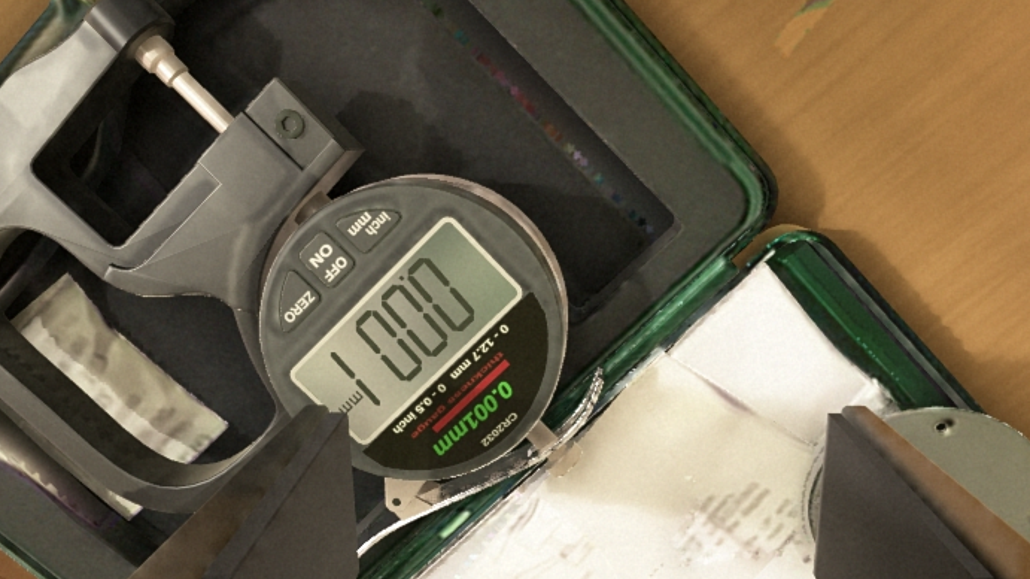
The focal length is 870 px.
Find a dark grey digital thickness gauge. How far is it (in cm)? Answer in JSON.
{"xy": [467, 332], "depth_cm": 15.6}
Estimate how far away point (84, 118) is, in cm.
16.2
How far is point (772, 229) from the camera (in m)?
0.187
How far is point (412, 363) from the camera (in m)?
0.158
